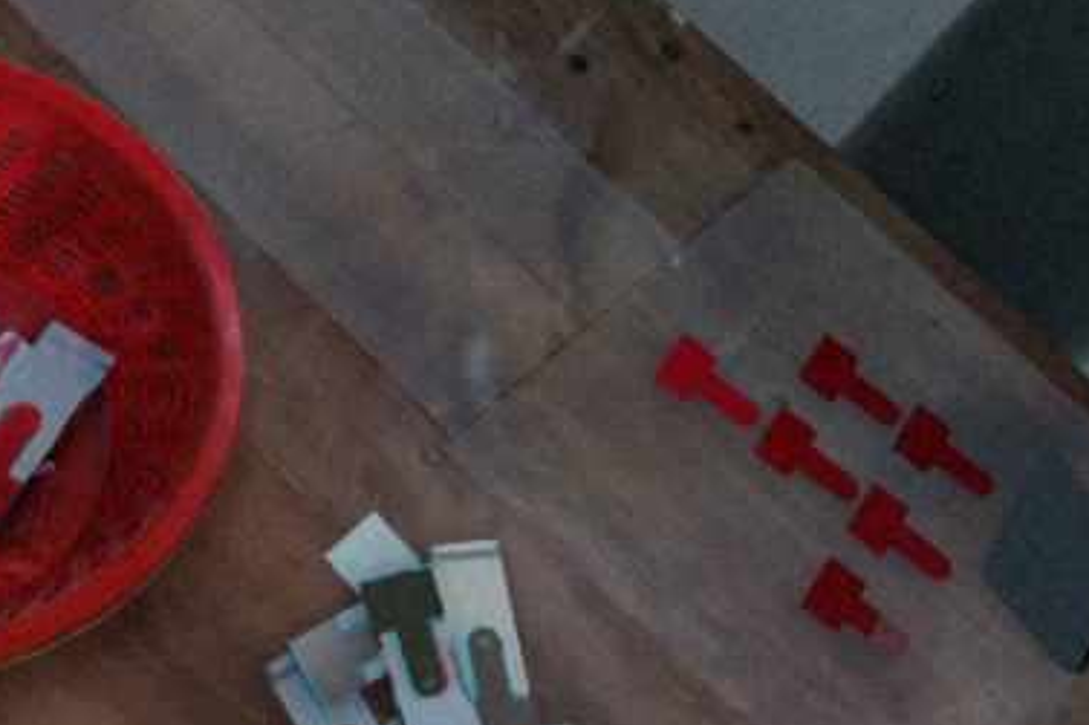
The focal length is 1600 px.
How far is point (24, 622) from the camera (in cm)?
38.0
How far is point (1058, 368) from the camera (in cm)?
57.8
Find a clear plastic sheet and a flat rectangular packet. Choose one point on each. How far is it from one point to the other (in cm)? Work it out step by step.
Clear plastic sheet: pixel (986, 651), depth ≈ 52.1 cm
Flat rectangular packet: pixel (492, 634), depth ≈ 47.6 cm
Difference in the image plane ≈ 16.4 cm
Depth difference = 52.1 - 47.6 = 4.5 cm
Total distance = √(difference in the image plane² + depth difference²) = √(16.4² + 4.5²) = 17.0 cm
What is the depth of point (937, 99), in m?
0.748
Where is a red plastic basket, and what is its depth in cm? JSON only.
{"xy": [102, 492], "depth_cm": 46.2}
